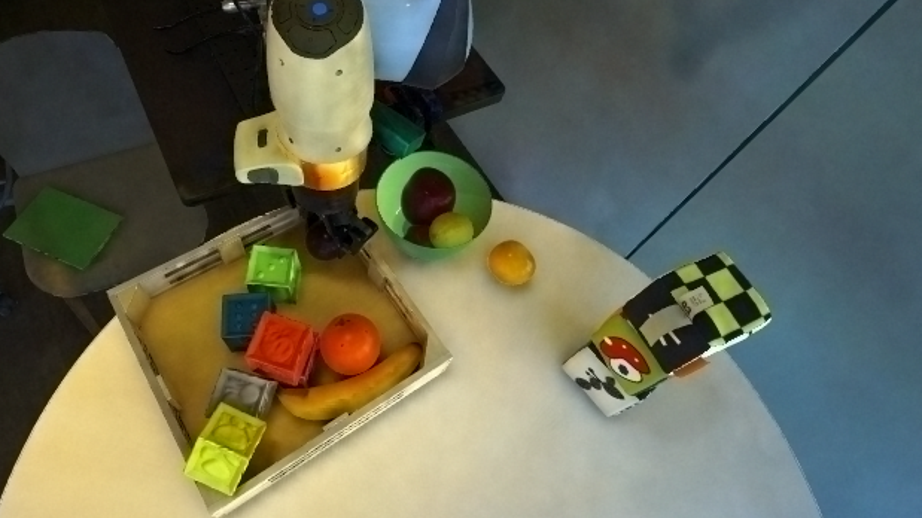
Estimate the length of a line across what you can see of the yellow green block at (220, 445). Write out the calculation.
Actual size ≈ 5.3 cm
Edges: (199, 435), (250, 461)
Size in the image = √((250 - 199)² + (461 - 435)²) = 57 px
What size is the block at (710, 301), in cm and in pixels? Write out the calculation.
Actual size ≈ 10.9 cm
Edges: (645, 345), (746, 278)
Size in the image = √((746 - 645)² + (345 - 278)²) = 121 px
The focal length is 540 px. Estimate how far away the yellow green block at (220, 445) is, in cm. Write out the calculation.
Distance = focal length × actual size / size in the image = 540 × 5.3 / 57 = 50.2 cm
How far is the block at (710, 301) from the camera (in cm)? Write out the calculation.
Distance = focal length × actual size / size in the image = 540 × 10.9 / 121 = 48.6 cm
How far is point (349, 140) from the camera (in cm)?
48.1
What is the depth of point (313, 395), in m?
0.601
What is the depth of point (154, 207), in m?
1.470
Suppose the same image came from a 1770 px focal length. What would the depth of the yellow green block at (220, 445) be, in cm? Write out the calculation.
Distance = focal length × actual size / size in the image = 1770 × 5.3 / 57 = 164.6 cm
